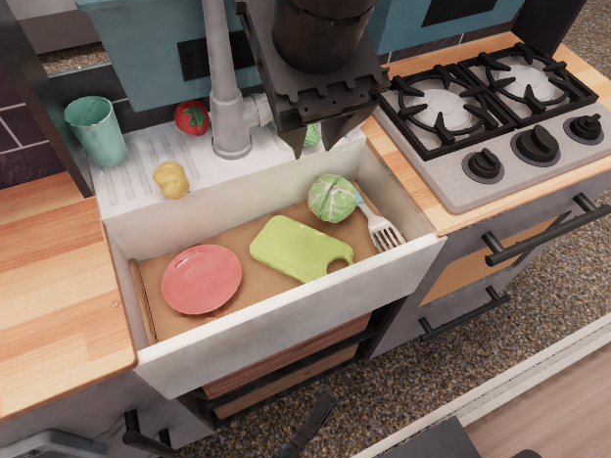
depth of the red plate @ (195,273) (metres): 0.50
the knob @ (483,162) to the green cabbage @ (336,203) dist (metres): 0.17
the green cabbage @ (336,203) distance from viewpoint (metres): 0.50
3D dist the teal cup @ (98,143) to the red plate @ (195,273) (metres): 0.18
measured depth of the teal cup @ (98,143) (metres): 0.43
pixel (52,387) compared to the green cutting board @ (299,241), nearer: pixel (52,387)
